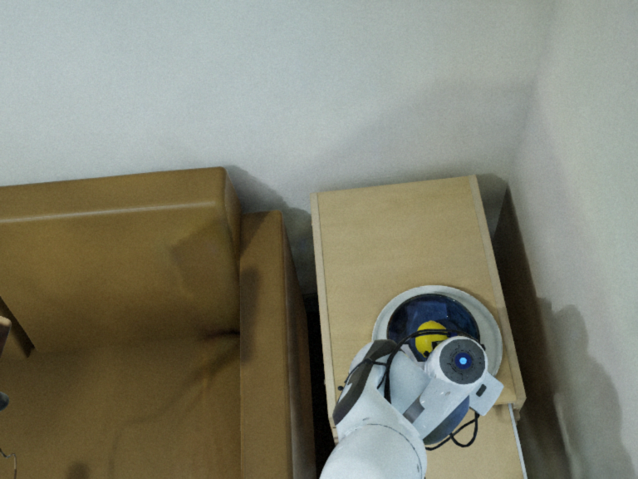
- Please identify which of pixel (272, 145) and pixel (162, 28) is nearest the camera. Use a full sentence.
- Of pixel (272, 145) and pixel (162, 28), the lower depth value goes to pixel (162, 28).
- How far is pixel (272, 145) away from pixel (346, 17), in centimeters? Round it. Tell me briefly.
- The distance from pixel (272, 145) to pixel (346, 17) is 39 centimeters.
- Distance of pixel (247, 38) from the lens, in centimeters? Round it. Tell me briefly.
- By my estimate, pixel (247, 38) is 135 centimeters from the camera.
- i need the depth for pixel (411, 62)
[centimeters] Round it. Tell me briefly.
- Pixel (411, 62) lies at roughly 144 centimeters from the camera.
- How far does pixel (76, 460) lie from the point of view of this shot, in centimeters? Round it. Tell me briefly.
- The camera sees pixel (76, 460) at a depth of 172 centimeters.
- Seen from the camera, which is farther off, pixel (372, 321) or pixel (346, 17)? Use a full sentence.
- Between pixel (372, 321) and pixel (346, 17), the one lying at greater depth is pixel (372, 321).
